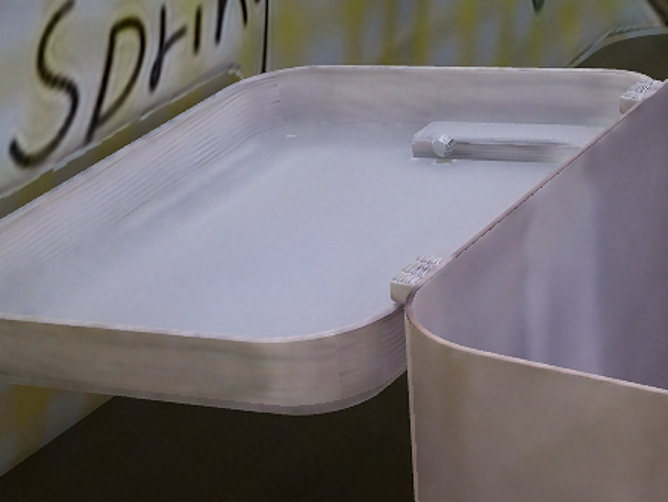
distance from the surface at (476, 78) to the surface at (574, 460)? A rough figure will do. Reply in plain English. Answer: Approximately 26 centimeters.
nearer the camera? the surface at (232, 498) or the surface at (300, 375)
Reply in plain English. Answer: The nearer one is the surface at (300, 375).
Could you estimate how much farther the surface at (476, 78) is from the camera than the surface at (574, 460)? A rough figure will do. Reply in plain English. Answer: Around 23 centimeters deeper.
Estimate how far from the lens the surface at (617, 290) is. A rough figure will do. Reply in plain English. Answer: 66 centimeters or so.
